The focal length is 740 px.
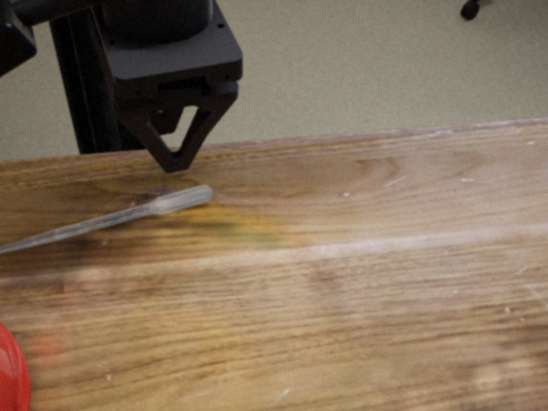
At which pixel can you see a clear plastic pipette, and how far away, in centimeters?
(186, 198), 50.5 centimeters

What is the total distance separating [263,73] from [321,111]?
0.712 feet

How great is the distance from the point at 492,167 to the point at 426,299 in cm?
13.8

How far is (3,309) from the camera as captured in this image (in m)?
0.454

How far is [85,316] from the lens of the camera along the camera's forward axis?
1.482 ft

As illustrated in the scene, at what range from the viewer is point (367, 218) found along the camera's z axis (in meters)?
0.512

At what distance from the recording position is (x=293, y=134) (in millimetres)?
1860

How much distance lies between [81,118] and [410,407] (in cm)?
66.0

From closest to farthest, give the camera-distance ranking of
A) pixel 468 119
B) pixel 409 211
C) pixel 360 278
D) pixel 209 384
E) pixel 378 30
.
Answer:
pixel 209 384, pixel 360 278, pixel 409 211, pixel 468 119, pixel 378 30

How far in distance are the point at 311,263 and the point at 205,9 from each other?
0.604 feet

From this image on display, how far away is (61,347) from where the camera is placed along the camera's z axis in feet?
1.433

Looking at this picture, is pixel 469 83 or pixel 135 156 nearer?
pixel 135 156

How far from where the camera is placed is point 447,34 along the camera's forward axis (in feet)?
7.132

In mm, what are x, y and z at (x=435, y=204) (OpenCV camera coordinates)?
(115, 0, 522)

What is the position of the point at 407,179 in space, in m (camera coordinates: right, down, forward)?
(0.098, -0.019, 0.538)

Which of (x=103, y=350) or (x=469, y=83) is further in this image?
(x=469, y=83)

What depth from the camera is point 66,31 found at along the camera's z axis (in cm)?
84.9

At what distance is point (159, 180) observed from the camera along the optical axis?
0.531 metres
